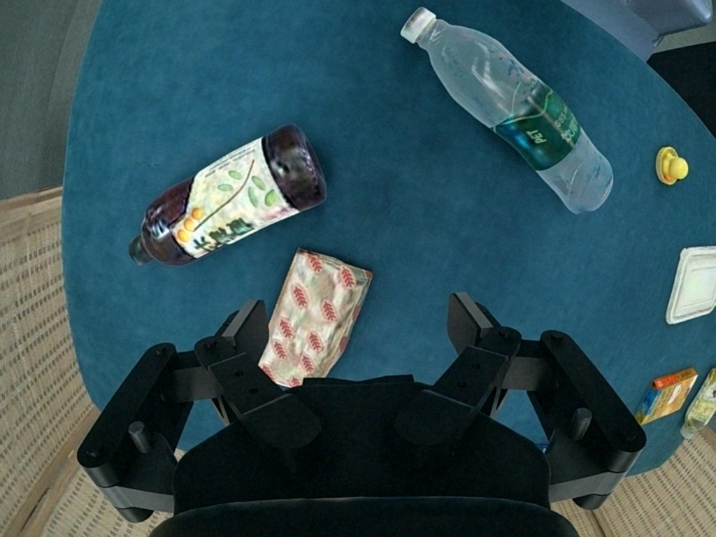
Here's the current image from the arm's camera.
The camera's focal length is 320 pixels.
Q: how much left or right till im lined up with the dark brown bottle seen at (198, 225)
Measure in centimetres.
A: Close to 11.8 cm to the left.
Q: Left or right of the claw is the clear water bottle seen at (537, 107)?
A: From what I can see, right.
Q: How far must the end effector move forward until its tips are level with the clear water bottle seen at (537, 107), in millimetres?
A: Around 84 mm to go.
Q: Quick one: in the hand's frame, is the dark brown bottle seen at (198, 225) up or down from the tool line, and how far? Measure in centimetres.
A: Go 2.9 cm up.
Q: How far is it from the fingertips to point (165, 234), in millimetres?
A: My estimate: 171 mm.
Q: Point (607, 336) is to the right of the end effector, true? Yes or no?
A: Yes.
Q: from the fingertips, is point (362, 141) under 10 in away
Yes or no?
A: Yes.
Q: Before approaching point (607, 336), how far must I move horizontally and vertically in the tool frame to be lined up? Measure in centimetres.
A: The gripper should go 33.5 cm to the right and 12.4 cm down.
